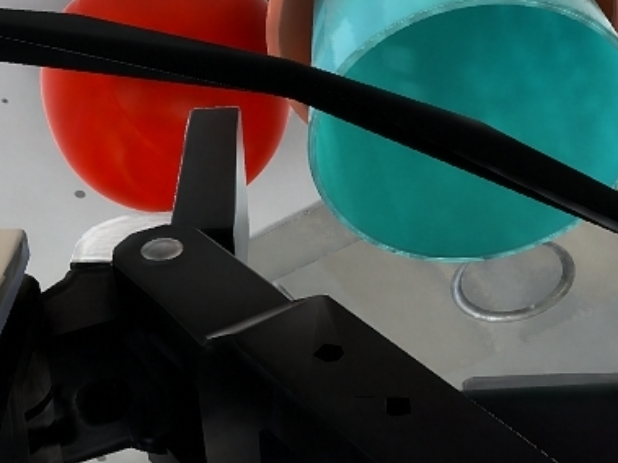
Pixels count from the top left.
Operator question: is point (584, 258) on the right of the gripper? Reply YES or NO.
YES
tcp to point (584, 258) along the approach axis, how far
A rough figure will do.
0.16 m
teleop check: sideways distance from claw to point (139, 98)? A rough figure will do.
left: 0.06 m
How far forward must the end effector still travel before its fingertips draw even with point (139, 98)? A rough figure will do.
0.02 m
